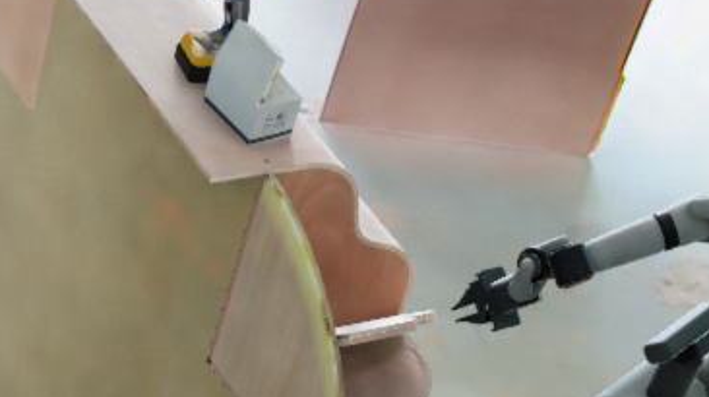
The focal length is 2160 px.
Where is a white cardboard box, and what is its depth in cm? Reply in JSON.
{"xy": [246, 111], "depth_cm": 347.8}
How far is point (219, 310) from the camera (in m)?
3.702
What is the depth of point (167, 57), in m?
3.633
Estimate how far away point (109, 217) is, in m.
3.983
